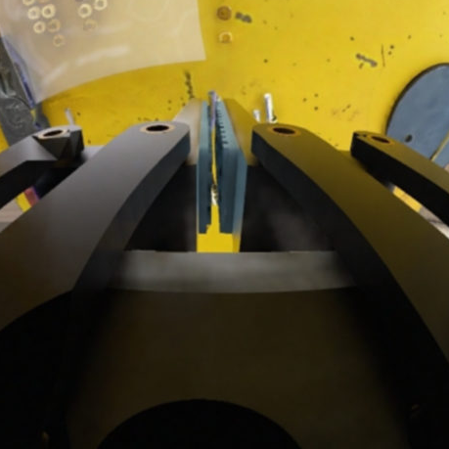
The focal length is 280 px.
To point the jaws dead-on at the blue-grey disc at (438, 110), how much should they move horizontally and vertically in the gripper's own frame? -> right: 14.3 cm / up: 1.7 cm
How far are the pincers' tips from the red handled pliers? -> approximately 11.1 cm
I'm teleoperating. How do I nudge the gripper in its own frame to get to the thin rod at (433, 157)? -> right: 15.7 cm / down: 1.7 cm / forward: 3.4 cm
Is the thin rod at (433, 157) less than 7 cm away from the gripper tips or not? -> no
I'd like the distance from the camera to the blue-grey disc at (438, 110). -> approximately 12.4 cm
